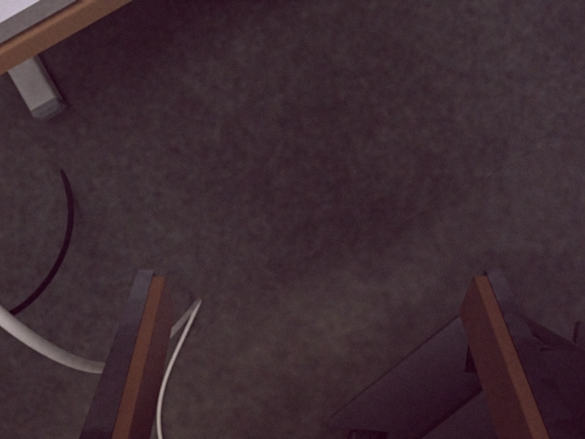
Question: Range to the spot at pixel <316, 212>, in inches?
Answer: Relative to the camera, the spot at pixel <316, 212> sits at a depth of 33.3 inches.

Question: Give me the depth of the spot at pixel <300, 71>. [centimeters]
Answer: The distance between the lens and the spot at pixel <300, 71> is 82.9 centimeters.

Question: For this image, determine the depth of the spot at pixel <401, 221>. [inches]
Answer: The spot at pixel <401, 221> lies at roughly 33.5 inches from the camera.

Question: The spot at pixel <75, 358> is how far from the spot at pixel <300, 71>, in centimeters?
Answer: The straight-line distance between the spot at pixel <300, 71> and the spot at pixel <75, 358> is 66.1 centimeters.

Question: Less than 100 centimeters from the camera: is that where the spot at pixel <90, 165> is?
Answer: yes

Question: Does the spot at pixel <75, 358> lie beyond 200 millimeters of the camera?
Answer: yes

